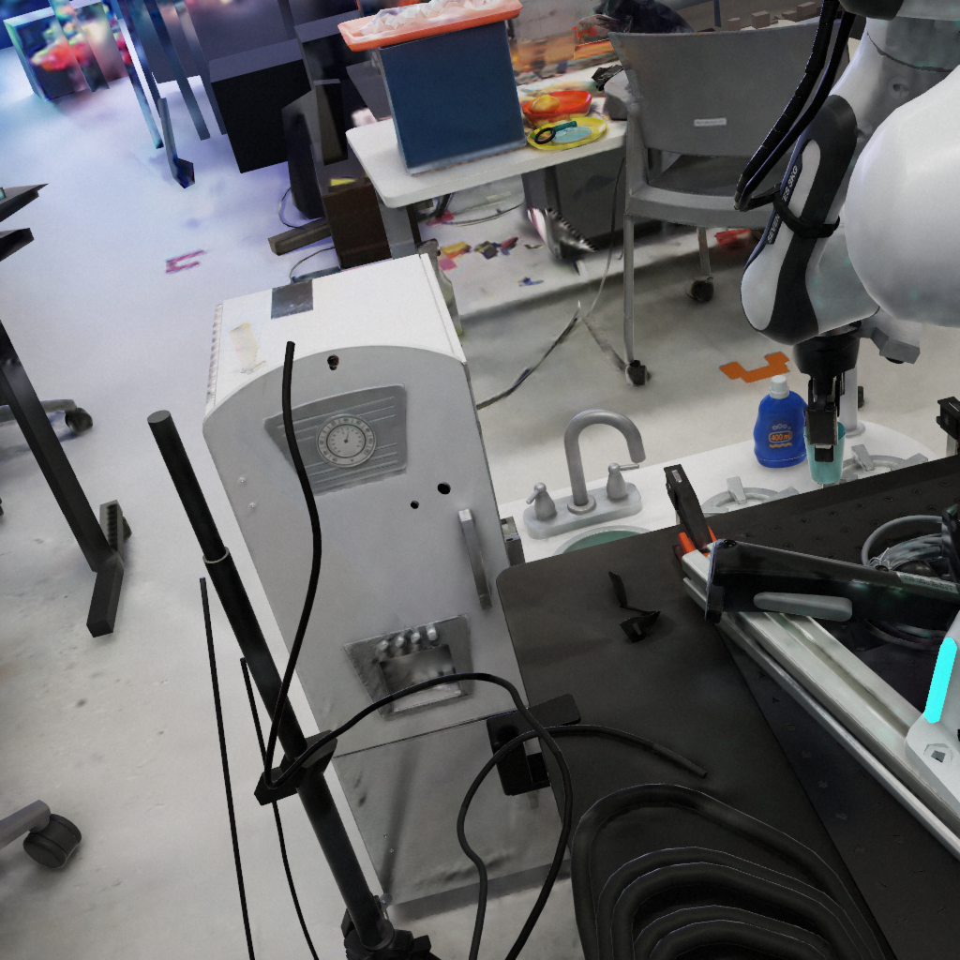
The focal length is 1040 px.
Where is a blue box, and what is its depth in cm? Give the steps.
Pixel: (446, 80)
Edge pixels: (390, 111), (515, 83)
Apparent size = √((515 - 390)² + (111 - 83)²) = 128 px
Physical size ≈ 27.5 cm
Distance from the camera = focal length × physical size / apparent size = 1040 × 27.5 / 128 = 223.4 cm
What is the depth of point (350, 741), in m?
1.226
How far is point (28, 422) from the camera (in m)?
1.999
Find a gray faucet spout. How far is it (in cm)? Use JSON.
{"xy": [622, 421], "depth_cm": 128.0}
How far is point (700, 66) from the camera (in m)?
2.001
